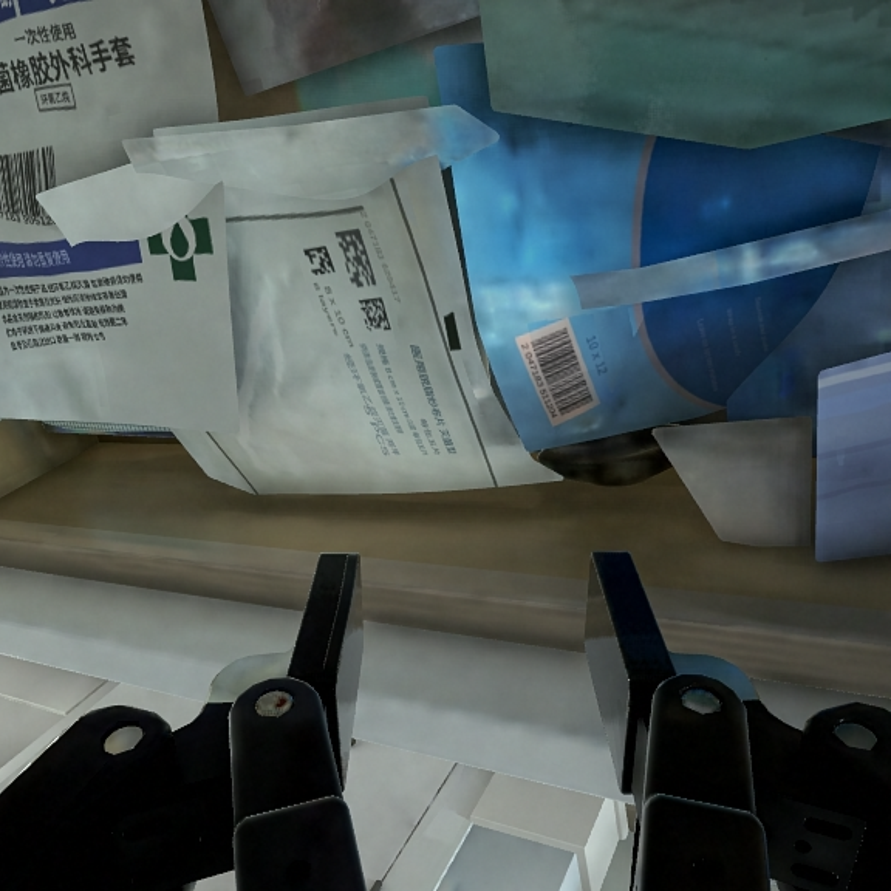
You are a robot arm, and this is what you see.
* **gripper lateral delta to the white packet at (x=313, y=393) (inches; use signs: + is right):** -2
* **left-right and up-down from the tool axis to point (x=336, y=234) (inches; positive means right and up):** (-1, 2)
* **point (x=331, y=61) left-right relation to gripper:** left
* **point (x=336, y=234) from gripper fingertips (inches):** 5
